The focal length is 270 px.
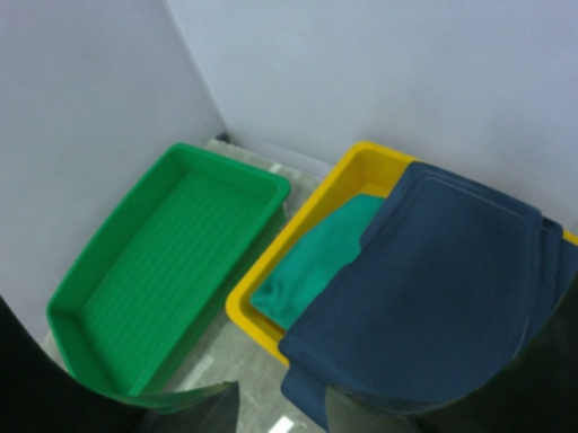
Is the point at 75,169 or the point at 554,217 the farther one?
the point at 75,169

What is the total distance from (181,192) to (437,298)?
0.408 m

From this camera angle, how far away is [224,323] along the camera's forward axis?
29.9cm

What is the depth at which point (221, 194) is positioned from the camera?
413mm

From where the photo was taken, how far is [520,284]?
0.173 metres

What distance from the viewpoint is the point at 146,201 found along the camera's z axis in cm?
41.1

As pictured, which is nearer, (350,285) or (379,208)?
(350,285)

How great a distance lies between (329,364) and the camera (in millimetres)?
188

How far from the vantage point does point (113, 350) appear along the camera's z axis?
0.305 meters

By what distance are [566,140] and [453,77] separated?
123 millimetres

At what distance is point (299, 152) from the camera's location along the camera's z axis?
0.477m

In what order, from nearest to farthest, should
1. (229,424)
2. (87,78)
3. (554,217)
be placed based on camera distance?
(229,424)
(554,217)
(87,78)

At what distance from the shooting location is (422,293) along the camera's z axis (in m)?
0.201

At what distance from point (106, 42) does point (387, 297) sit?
1.600 ft

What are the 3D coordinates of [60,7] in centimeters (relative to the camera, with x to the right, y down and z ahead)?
(-31.4, -28.8, 20.2)

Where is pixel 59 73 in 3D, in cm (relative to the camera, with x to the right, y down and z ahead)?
(-32.8, -20.4, 25.7)

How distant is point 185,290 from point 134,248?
5.54 inches

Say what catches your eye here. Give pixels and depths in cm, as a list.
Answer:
- teal cloth (331, 246): 24.9 cm
- green tray (225, 211): 39.1 cm
